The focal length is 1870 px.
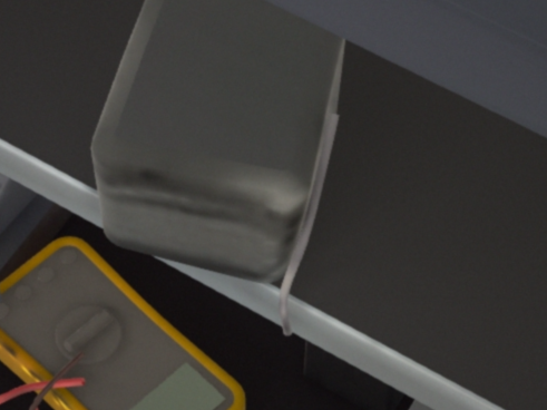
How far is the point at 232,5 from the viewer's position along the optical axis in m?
0.911

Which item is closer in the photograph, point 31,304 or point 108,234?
point 108,234

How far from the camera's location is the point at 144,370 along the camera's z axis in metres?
1.088

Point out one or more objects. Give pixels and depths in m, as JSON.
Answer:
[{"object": "yellow meter", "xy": [113, 404], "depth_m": 1.074}]

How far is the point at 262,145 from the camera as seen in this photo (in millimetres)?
861

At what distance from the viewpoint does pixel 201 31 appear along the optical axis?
899 mm

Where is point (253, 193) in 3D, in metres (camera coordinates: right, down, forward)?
(-0.009, -0.005, 0.853)

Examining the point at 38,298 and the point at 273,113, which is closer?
the point at 273,113

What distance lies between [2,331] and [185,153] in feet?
0.942

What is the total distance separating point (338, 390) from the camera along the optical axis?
1123 millimetres

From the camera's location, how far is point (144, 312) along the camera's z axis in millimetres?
1108

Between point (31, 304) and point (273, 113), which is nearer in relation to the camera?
point (273, 113)

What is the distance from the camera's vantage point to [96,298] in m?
1.113

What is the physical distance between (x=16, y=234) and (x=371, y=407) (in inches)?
9.57

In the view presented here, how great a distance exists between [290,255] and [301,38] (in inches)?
4.14

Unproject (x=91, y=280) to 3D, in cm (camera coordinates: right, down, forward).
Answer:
(-10.9, 4.5, 112.0)

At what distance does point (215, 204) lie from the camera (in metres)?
0.866

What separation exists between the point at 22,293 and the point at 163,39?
0.272m
